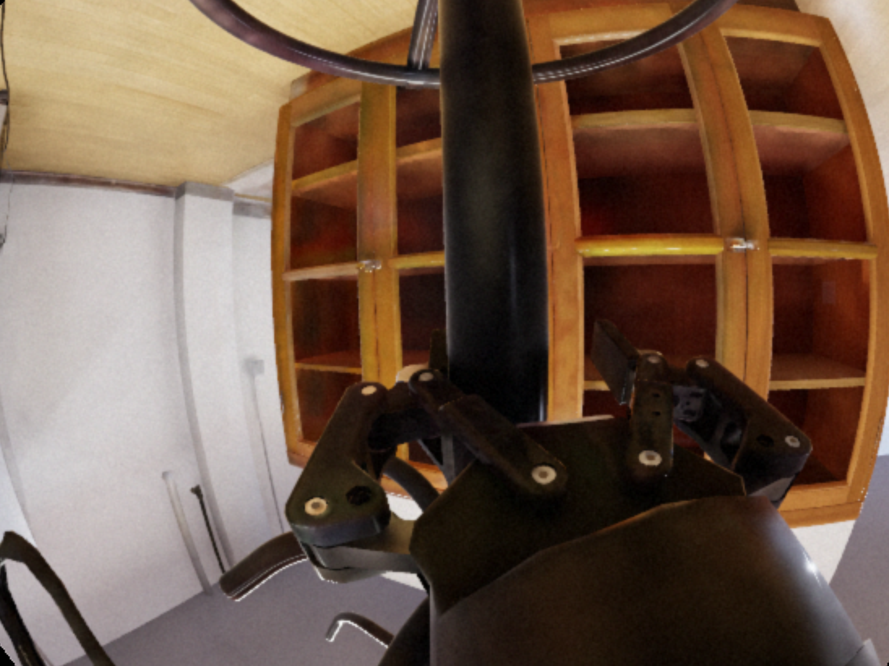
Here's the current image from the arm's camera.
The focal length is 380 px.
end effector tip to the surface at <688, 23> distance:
24 centimeters
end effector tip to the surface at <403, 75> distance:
24 centimeters
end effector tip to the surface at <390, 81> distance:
24 centimeters
